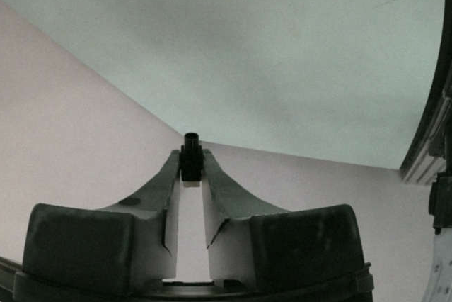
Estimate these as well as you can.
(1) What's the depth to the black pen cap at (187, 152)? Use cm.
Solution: The camera sees the black pen cap at (187, 152) at a depth of 13.8 cm.
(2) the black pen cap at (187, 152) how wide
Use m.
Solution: A gripper closing on the black pen cap at (187, 152) needs an opening of about 0.013 m.
